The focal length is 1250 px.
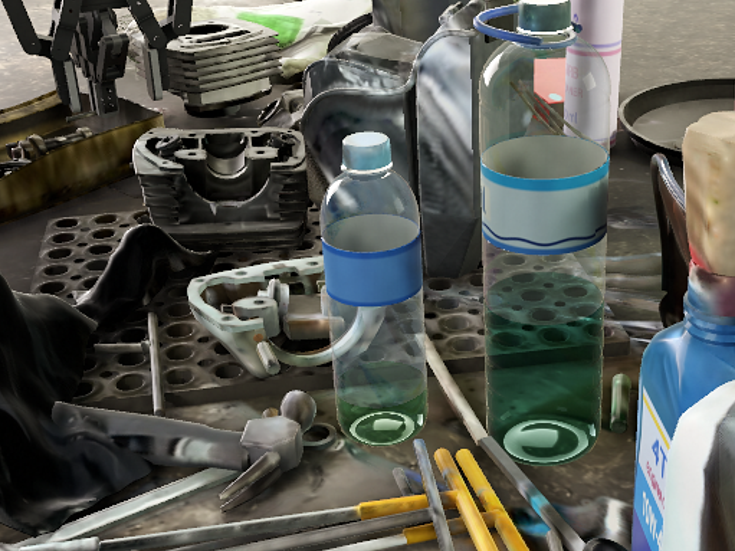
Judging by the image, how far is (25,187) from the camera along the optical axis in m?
1.23

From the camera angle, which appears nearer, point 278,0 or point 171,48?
point 171,48

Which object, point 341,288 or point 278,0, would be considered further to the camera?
point 278,0

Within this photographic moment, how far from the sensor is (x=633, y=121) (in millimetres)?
1404

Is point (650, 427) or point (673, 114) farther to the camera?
point (673, 114)

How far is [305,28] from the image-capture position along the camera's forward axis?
1.66 meters

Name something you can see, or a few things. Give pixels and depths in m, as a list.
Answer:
- green liquid bottle [560,88]: 0.698 m

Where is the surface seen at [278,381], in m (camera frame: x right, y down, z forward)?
(-0.064, 0.077, 0.916)

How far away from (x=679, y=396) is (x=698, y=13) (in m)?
1.36

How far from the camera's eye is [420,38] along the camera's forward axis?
1.00 meters

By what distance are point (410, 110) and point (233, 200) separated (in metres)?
0.22

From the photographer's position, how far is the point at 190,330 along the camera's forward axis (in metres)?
1.00

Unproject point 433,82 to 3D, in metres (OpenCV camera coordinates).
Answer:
(0.049, -0.143, 0.934)

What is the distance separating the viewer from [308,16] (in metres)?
1.66

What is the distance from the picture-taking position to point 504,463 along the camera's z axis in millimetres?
798

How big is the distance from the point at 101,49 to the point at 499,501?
2.253 feet

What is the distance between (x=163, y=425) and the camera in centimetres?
84.6

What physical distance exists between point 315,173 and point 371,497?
31.6 cm
